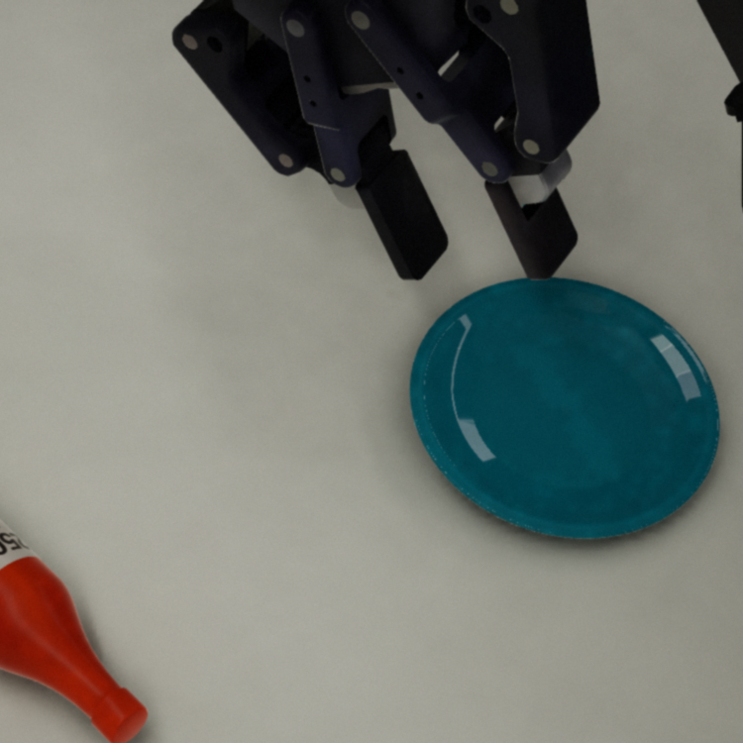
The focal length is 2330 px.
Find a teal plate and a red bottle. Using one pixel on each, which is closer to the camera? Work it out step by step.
Teal plate: pixel (530, 385), depth ~ 75.0 cm
Red bottle: pixel (45, 617), depth ~ 66.3 cm
Comparison: 66.3 < 75.0
Answer: red bottle
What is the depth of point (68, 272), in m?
0.783
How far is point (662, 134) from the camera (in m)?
0.832
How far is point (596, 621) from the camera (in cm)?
70.3
